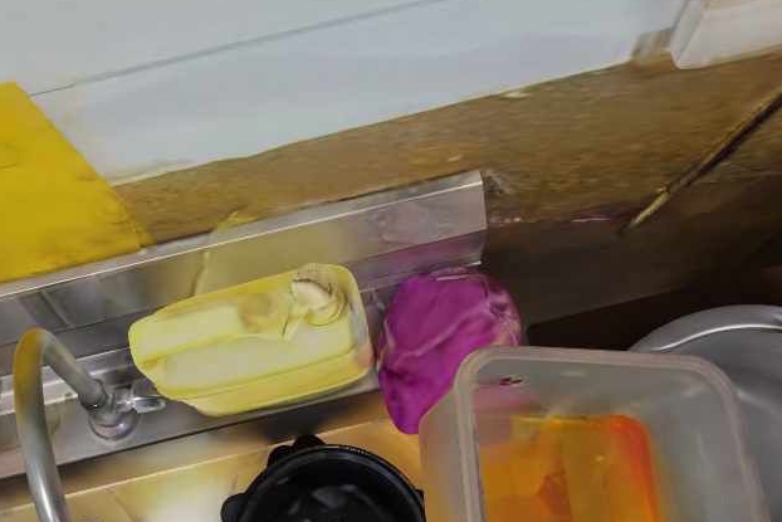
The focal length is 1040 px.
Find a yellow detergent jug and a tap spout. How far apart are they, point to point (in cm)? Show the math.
Yellow detergent jug: at (213, 355), depth: about 69.2 cm
Tap spout: at (30, 405), depth: about 58.1 cm
Difference across the image: about 9.1 cm
Depth difference = 69.2 - 58.1 = 11.1 cm
Straight-line distance = sqrt(difference across the image^2 + depth difference^2) = sqrt(9.1^2 + 11.1^2) = 14.4 cm
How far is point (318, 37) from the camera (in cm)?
54.2
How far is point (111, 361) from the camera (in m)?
0.88
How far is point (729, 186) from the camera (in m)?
0.99
